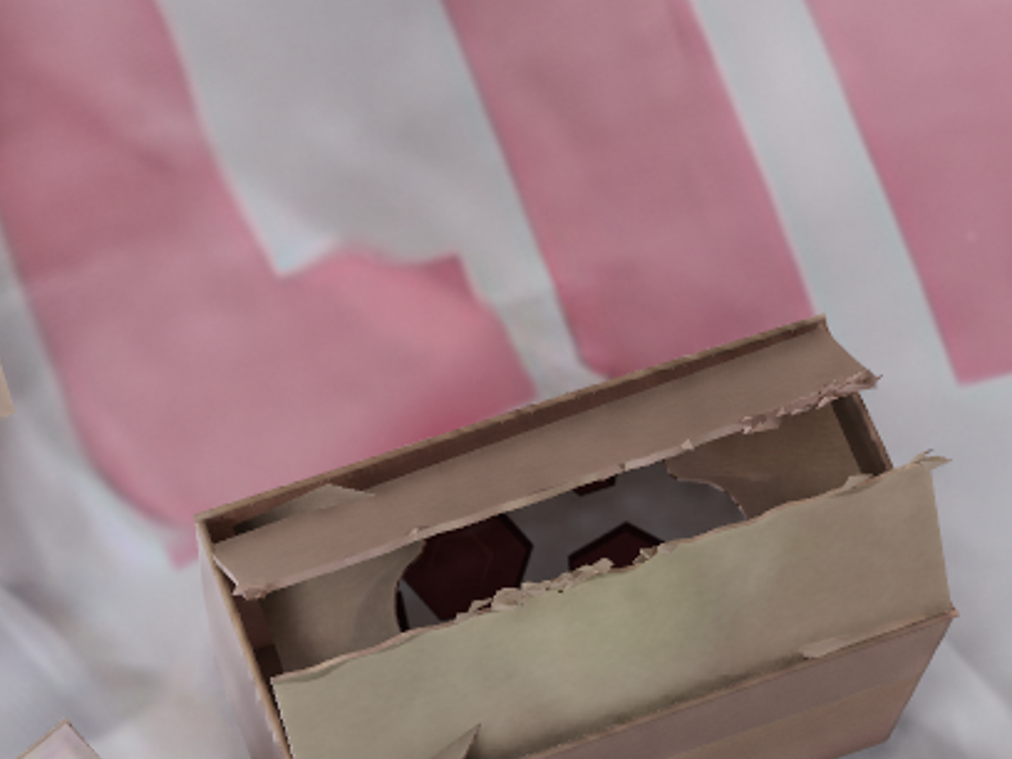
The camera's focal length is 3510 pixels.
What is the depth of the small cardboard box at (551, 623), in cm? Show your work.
Actual size ≈ 22.8 cm
Opposite edges: (242, 734), (934, 488)
Apparent size = sqrt((934 - 242)^2 + (734 - 488)^2) = 734 px
Depth = focal length * actual size / apparent size = 3510 * 22.8 / 734 = 109.0 cm
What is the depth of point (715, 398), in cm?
109.8
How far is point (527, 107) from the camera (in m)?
1.304
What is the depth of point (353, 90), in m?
1.298
